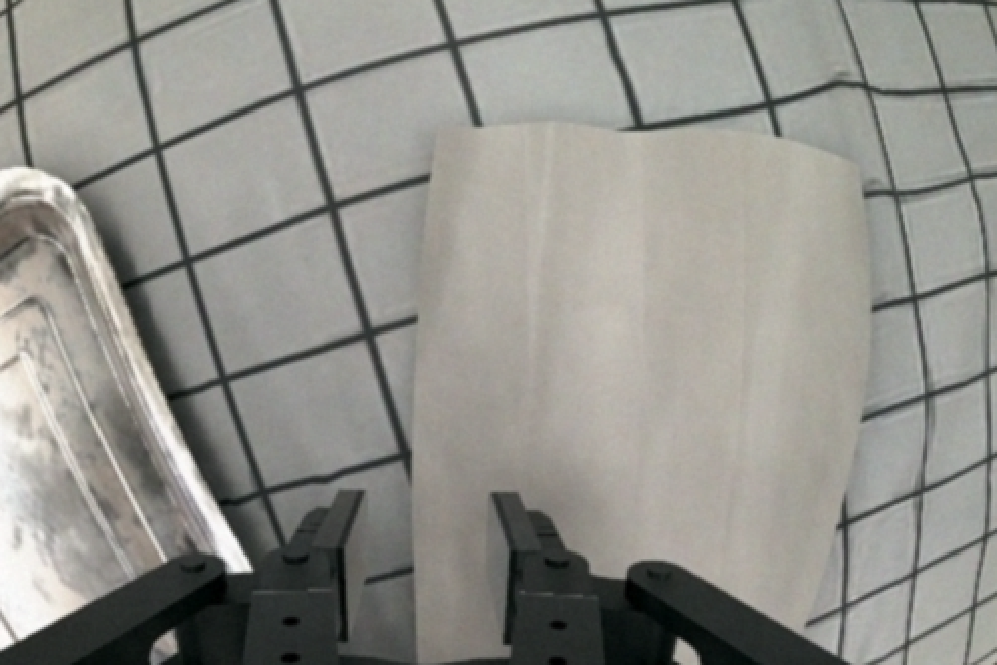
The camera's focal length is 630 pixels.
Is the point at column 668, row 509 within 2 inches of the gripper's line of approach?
no
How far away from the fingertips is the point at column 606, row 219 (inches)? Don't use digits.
four inches
